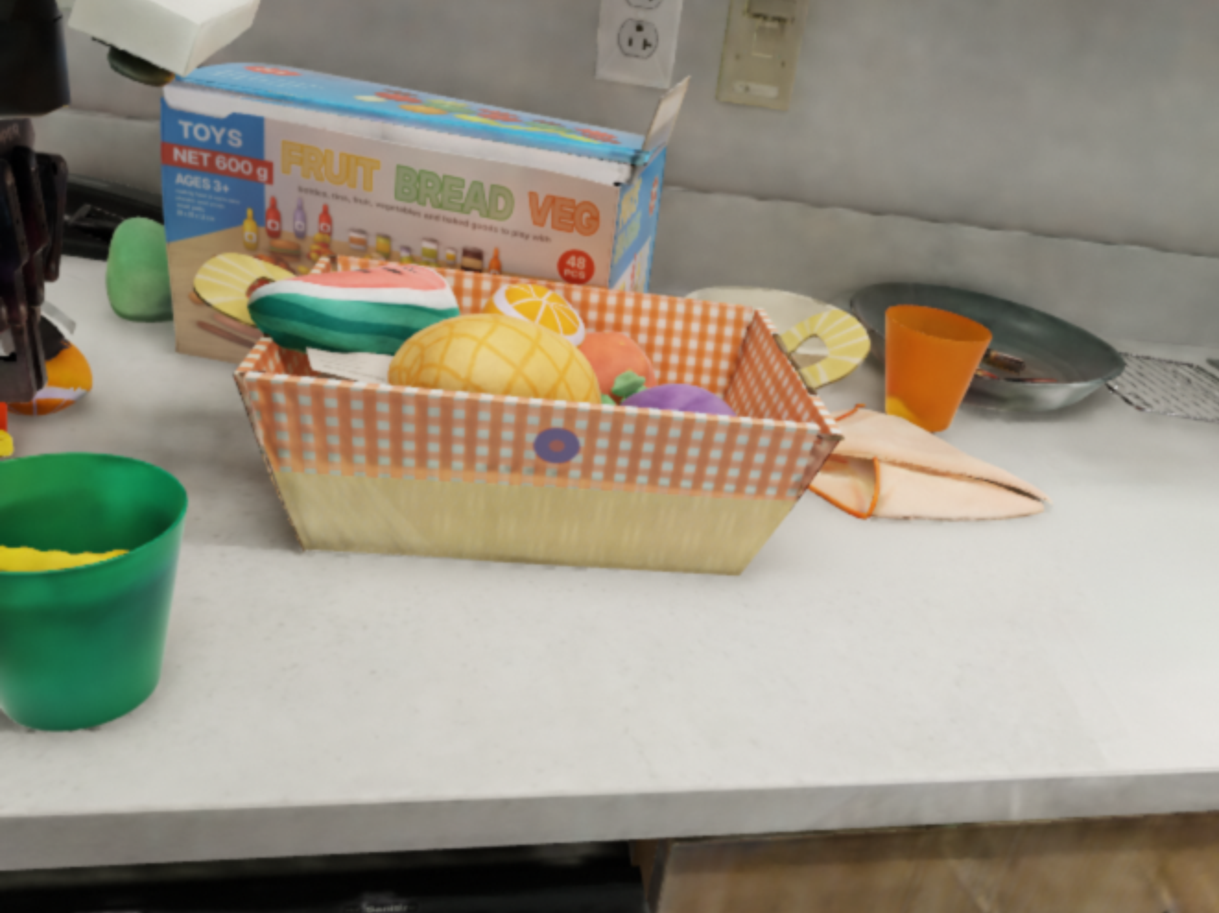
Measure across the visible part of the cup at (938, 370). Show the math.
Real size ≈ 6.7 cm
Endpoints: (885, 348), (969, 384)
Size in pixels = sqrt((969 - 885)^2 + (384 - 348)^2) = 91 px
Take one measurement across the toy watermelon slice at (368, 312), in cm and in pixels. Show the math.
Real size ≈ 10.4 cm
Endpoints: (258, 327), (455, 301)
Size in pixels = sqrt((455 - 258)^2 + (327 - 301)^2) = 199 px
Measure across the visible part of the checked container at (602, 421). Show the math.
Real size ≈ 26.6 cm
Endpoints: (243, 402), (842, 435)
Size in pixels = sqrt((842 - 243)^2 + (435 - 402)^2) = 600 px
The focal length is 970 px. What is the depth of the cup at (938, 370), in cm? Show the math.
Distance from the camera = focal length * real size / size in pixels = 970 * 6.7 / 91 = 71.4 cm
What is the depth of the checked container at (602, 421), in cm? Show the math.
Distance from the camera = focal length * real size / size in pixels = 970 * 26.6 / 600 = 43.0 cm
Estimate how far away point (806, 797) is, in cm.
39.3
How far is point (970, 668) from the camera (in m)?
0.479
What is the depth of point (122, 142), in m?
0.787
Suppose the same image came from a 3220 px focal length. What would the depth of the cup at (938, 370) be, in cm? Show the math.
Distance from the camera = focal length * real size / size in pixels = 3220 * 6.7 / 91 = 237.1 cm
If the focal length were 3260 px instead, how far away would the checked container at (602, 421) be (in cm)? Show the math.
Distance from the camera = focal length * real size / size in pixels = 3260 * 26.6 / 600 = 144.5 cm
